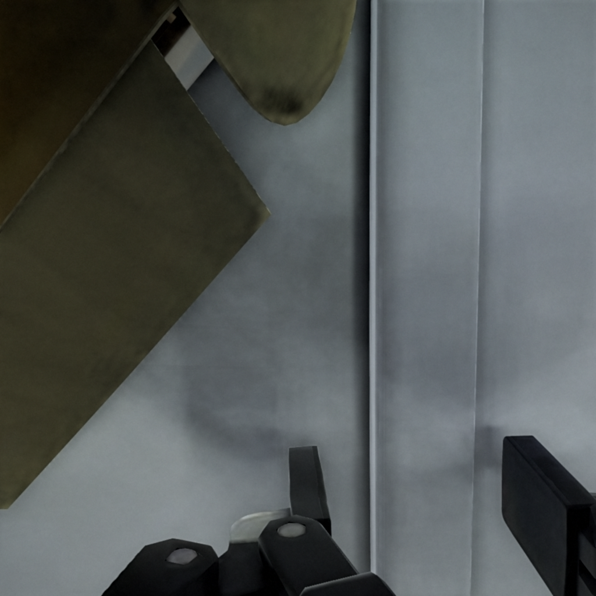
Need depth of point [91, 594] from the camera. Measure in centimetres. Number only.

19.3

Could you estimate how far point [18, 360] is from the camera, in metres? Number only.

0.130

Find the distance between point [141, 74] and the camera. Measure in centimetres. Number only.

11.1

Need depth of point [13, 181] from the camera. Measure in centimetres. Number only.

11.4

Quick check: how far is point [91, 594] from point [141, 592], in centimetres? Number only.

10.3

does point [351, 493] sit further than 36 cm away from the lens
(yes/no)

no

